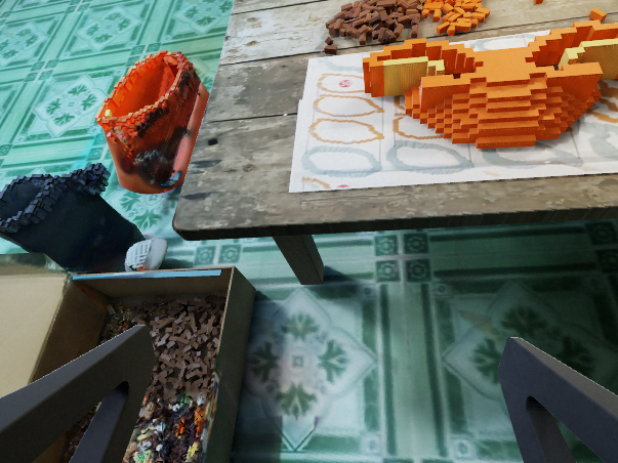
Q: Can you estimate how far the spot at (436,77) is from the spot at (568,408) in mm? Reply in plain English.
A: Around 322 millimetres, point to point.
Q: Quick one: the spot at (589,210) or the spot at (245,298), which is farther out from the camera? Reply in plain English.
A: The spot at (245,298) sits farther back.
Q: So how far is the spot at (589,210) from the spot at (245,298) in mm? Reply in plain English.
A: Roughly 484 millimetres in a straight line.
